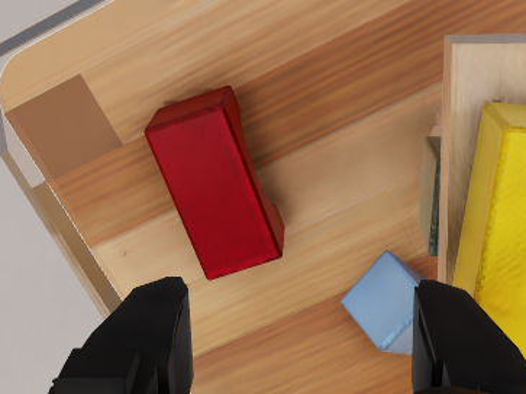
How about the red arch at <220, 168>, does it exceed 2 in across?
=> no
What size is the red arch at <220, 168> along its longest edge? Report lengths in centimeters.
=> Physically, the red arch at <220, 168> is about 6.4 cm in length.
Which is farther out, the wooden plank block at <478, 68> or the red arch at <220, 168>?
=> Of the pair the wooden plank block at <478, 68> and the red arch at <220, 168>, the one farther out is the red arch.
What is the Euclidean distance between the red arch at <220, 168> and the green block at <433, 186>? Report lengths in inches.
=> Between the red arch at <220, 168> and the green block at <433, 186>, the distance is 3.4 in.
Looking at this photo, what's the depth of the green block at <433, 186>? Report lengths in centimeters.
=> In camera coordinates, the green block at <433, 186> has a depth of 26.2 cm.
